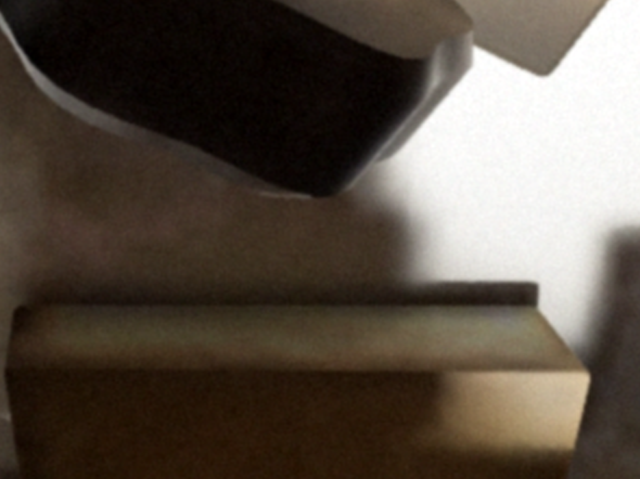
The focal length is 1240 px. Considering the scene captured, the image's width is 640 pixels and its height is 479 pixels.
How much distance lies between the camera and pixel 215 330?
0.105 metres

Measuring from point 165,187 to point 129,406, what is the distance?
0.019m

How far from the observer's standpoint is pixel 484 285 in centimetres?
11.1

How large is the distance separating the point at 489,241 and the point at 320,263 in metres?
0.015

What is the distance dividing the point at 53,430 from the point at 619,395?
2.07 inches

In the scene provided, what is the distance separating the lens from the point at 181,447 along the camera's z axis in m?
0.102

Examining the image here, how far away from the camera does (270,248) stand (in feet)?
0.356

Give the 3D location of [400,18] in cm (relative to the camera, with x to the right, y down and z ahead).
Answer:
(0.4, -1.2, 7.0)

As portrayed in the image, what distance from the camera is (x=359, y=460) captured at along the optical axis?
0.103 meters

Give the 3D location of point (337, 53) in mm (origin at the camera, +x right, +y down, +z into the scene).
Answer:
(1, -10, 64)

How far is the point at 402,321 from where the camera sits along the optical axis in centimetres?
10.7

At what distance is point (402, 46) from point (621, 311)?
0.054 meters

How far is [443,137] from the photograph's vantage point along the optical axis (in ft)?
0.340

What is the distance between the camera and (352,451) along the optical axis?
10.3 cm

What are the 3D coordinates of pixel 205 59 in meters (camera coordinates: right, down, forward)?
(-0.006, -0.009, 0.063)

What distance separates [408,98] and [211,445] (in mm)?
46

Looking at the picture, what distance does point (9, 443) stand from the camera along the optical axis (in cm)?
12.3
